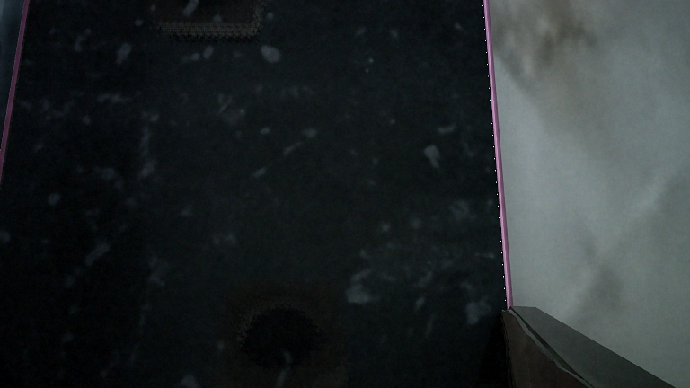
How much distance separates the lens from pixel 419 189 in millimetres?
106

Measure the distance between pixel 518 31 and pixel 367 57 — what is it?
0.153 ft

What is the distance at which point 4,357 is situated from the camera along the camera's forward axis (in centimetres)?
9.7

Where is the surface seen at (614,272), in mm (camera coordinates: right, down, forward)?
(47, 14, 132)

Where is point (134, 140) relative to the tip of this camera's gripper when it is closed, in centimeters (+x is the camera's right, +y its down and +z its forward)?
(-1.7, -2.9, 0.5)

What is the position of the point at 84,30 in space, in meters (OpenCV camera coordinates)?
(-0.039, -0.025, 0.114)

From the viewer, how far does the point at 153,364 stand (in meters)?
0.10

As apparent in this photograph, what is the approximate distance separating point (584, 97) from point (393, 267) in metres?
0.06

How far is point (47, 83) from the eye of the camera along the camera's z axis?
0.11m

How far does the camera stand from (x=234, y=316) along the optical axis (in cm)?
10.0

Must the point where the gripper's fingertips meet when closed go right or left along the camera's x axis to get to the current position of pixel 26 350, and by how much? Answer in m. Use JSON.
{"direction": "left", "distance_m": 0.028}

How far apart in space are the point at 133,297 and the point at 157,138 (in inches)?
0.91

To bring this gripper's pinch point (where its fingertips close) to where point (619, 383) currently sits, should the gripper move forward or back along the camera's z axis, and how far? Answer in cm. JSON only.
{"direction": "back", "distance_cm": 3.3}

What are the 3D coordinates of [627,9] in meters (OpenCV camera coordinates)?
(0.055, -0.036, 0.147)

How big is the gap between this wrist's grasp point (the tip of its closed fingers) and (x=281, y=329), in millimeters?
7

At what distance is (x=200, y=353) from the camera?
9.8 cm

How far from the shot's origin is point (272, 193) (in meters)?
0.11

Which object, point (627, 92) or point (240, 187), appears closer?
point (240, 187)

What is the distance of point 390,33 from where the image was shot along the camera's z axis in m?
0.12

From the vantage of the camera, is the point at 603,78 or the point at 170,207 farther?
the point at 603,78

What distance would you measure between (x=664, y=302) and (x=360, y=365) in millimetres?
62

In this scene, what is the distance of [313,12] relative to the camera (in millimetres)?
116

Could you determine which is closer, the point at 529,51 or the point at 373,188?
the point at 373,188

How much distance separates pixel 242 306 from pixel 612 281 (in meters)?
0.07
